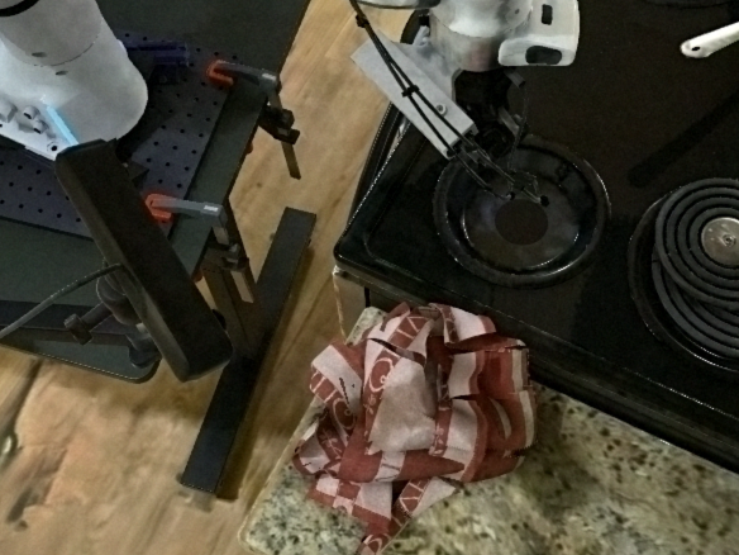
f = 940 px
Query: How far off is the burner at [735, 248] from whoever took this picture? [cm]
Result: 93.2
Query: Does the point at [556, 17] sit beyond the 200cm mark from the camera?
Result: nope
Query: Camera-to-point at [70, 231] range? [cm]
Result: 113.5
